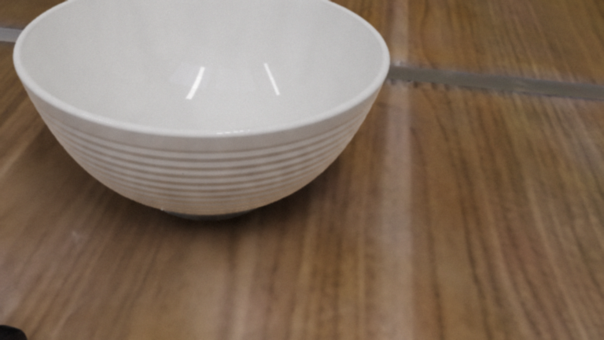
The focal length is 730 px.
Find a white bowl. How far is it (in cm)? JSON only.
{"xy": [138, 105], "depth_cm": 32.5}
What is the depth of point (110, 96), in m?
0.317
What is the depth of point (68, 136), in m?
0.241
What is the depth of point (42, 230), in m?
0.282
